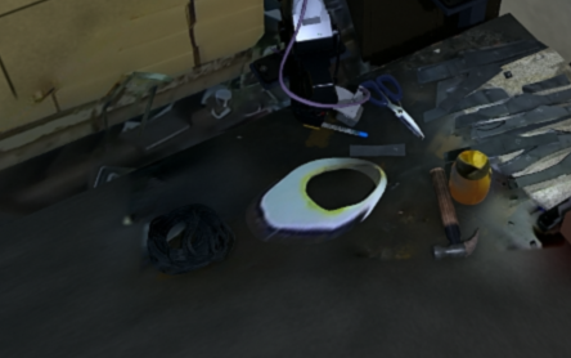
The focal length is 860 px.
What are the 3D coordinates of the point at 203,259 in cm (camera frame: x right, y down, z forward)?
(-15.0, 14.8, 159.0)

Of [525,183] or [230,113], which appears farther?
[230,113]

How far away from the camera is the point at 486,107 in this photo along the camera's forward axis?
1782 mm

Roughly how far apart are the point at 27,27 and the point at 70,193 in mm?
565

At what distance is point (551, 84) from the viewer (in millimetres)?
1816

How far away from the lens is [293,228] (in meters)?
1.64

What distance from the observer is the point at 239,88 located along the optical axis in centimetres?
244.4

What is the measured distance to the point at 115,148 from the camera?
7.876 ft

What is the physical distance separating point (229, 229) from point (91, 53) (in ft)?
2.22

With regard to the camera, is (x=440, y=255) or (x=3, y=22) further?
(x=3, y=22)

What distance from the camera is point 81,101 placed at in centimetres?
215.9

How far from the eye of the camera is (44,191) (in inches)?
92.24

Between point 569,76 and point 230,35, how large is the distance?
860mm

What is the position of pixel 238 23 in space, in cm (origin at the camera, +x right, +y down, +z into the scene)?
(-12.1, -40.0, 222.1)

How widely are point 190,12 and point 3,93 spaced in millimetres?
489

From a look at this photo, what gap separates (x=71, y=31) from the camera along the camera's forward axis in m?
1.99
